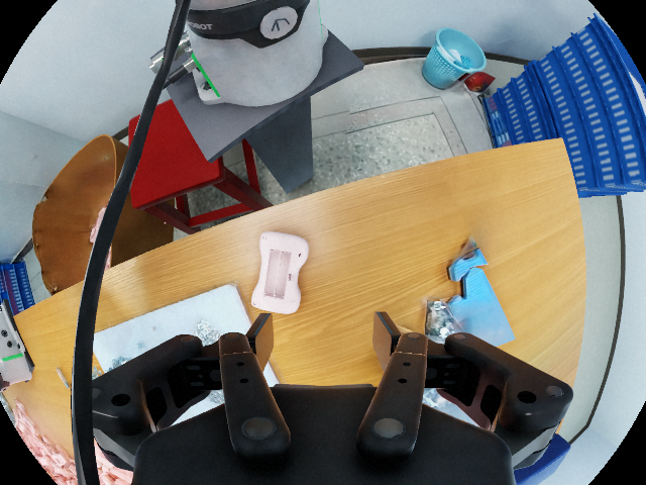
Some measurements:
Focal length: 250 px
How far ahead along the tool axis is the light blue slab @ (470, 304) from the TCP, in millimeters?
About 113 millimeters, forward only.
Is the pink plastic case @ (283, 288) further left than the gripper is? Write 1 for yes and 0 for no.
1
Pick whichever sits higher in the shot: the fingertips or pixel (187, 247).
In the shot, pixel (187, 247) appears higher than the fingertips.
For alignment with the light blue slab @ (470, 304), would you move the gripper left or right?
right
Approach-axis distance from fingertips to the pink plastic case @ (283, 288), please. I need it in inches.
I'd say 4.9 inches.
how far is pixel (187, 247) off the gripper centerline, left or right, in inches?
Roughly 6.3 inches left for pixel (187, 247).
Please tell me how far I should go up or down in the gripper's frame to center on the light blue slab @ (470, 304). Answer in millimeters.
You'd move 31 millimeters down.
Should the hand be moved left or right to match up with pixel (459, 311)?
For pixel (459, 311), it's right.
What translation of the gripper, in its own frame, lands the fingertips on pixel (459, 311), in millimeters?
Move 161 millimeters right, 38 millimeters down and 113 millimeters forward.
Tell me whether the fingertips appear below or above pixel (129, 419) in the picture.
In the picture, the fingertips are above pixel (129, 419).
